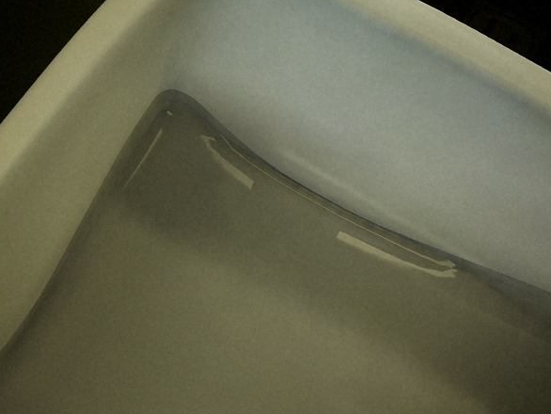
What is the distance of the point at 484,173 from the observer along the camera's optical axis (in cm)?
70.0

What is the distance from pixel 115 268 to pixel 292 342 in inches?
3.14

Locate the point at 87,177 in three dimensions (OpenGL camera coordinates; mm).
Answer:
(-77, 12, -698)

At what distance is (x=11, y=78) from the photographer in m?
0.759

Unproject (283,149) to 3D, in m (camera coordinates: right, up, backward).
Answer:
(0.003, 0.025, -0.742)

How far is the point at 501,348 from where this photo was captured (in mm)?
718

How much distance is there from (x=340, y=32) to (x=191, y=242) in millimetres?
111

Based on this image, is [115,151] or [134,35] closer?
[134,35]

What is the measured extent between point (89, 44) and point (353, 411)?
0.182 meters

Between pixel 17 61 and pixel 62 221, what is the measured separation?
0.358ft

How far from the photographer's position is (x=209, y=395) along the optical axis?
2.248 feet

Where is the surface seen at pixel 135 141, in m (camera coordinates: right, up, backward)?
(-0.060, 0.028, -0.739)

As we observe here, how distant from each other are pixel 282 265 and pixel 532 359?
112 mm

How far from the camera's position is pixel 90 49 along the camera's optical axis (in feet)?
2.107

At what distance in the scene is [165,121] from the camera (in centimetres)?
75.2

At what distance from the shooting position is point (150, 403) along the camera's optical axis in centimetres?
68.0

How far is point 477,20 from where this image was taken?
0.812 metres

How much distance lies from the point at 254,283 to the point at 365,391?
0.066 m

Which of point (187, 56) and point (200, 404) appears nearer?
point (200, 404)

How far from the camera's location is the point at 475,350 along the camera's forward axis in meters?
0.715
